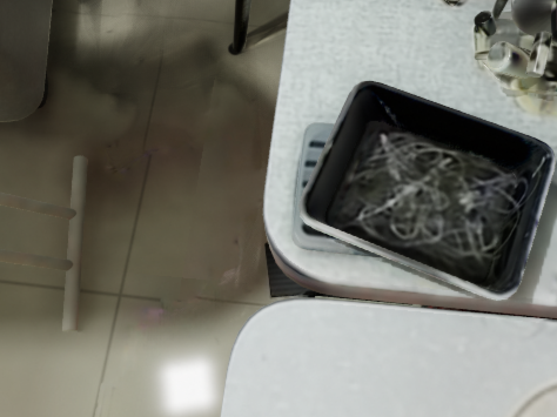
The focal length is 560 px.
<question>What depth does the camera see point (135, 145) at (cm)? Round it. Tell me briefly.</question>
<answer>Maybe 116 cm.</answer>
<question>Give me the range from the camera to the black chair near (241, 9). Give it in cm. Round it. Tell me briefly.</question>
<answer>109 cm or so.</answer>
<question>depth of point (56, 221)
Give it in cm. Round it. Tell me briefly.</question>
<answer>The depth is 111 cm.</answer>
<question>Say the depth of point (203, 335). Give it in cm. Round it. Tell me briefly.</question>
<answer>The camera is 102 cm from point (203, 335).</answer>
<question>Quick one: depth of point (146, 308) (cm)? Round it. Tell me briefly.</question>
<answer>Looks like 104 cm.</answer>
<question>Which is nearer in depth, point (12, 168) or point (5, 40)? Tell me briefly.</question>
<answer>The closer one is point (5, 40).</answer>
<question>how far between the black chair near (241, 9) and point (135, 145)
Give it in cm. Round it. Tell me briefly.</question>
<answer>roughly 34 cm</answer>
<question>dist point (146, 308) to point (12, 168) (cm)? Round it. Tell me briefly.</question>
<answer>Best guess: 40 cm.</answer>
